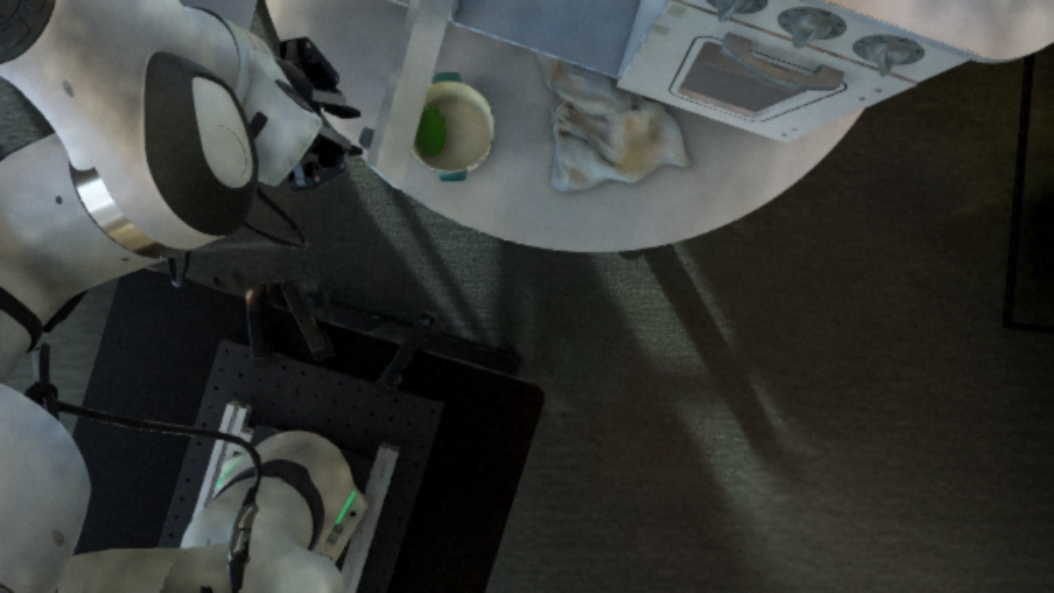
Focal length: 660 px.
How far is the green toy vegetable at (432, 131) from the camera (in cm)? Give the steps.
Physical size ≈ 7.2 cm
Endpoints: (432, 105), (432, 156)
Apparent size = 156 - 105 = 51 px
Distance from the camera = focal length · physical size / apparent size = 660 · 7.2 / 51 = 93.2 cm
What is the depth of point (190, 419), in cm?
87.8
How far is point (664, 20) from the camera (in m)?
0.68
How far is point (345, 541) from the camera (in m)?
0.85
